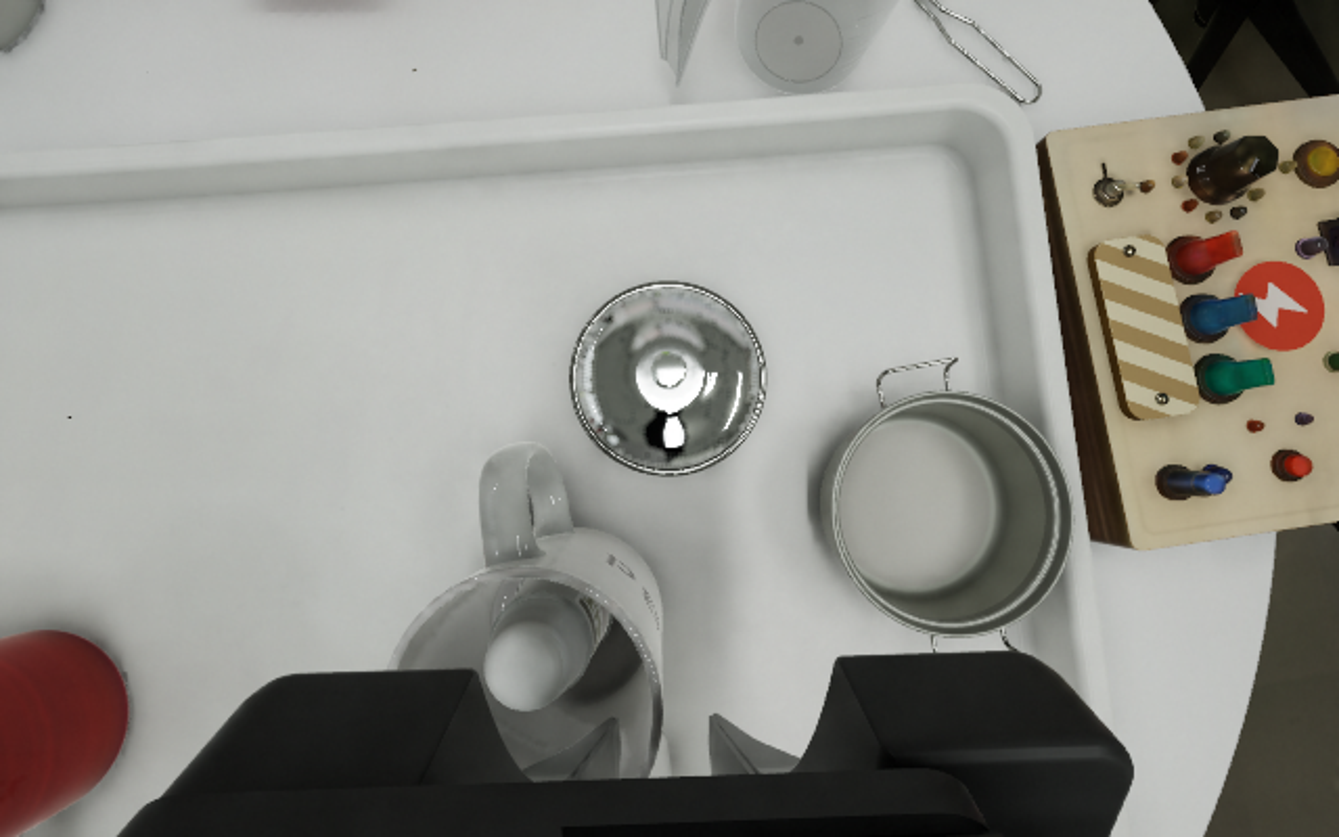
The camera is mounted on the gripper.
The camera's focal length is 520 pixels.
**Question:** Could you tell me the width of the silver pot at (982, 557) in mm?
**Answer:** 101

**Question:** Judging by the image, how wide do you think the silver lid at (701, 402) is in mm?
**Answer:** 94

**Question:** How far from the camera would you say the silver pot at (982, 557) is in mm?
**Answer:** 245

